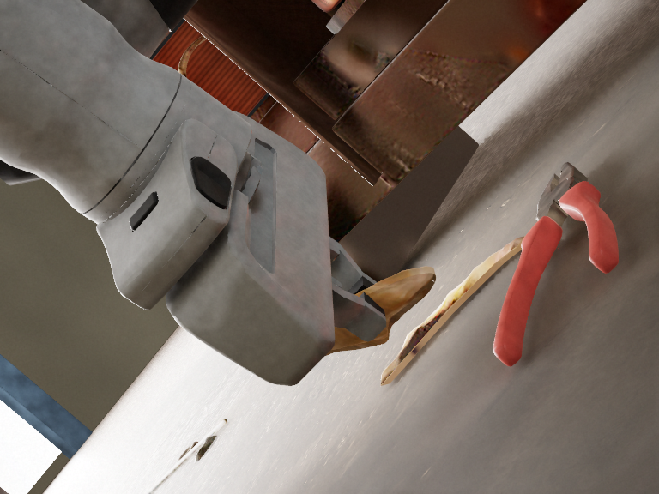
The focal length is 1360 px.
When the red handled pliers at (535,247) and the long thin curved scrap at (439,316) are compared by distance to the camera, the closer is the red handled pliers.
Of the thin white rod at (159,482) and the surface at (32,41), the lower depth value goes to the surface at (32,41).
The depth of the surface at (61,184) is 67.6 centimetres.
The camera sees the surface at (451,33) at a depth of 93.7 centimetres.
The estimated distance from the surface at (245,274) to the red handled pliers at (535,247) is 16.3 centimetres.
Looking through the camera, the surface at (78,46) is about 64.7 centimetres away.
